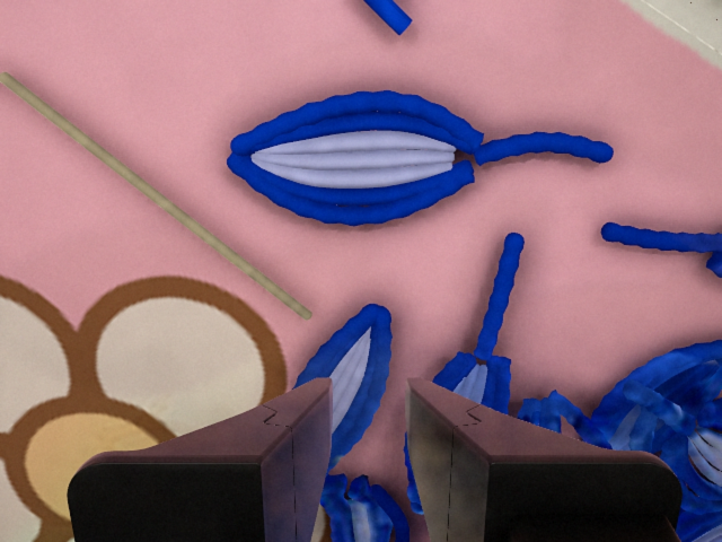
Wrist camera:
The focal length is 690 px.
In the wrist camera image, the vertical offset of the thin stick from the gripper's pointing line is 2.5 inches up.
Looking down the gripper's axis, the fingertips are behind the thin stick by 1.9 inches.
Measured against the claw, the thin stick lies left.
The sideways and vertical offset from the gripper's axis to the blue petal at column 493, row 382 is 1.6 inches right and 0.8 inches down.
